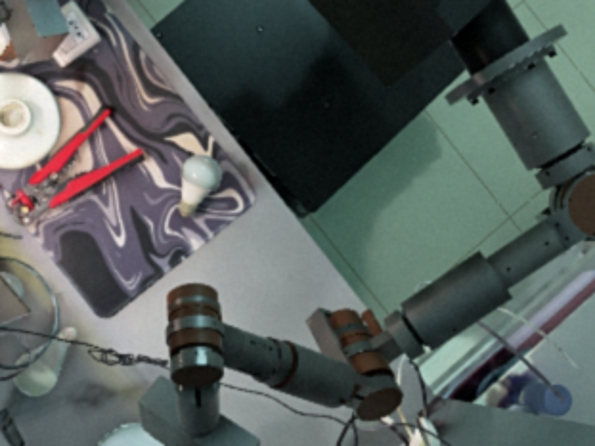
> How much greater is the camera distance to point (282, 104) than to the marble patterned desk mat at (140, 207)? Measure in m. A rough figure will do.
0.5
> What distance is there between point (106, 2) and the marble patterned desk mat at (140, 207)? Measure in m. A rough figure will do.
0.3
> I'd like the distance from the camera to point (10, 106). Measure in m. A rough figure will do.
1.4
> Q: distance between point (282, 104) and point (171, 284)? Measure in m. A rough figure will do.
0.6
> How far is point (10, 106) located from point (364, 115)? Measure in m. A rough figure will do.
0.8
